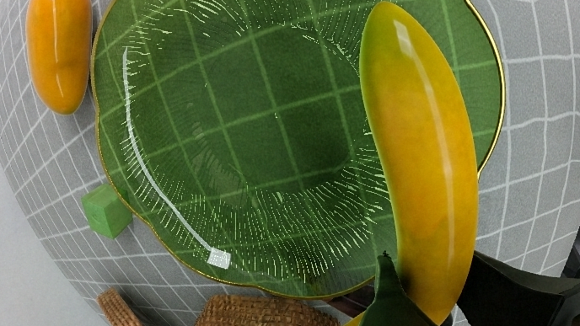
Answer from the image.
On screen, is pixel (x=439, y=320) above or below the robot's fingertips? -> below
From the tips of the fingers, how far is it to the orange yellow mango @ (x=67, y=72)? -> 0.253 m
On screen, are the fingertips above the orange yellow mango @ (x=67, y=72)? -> no
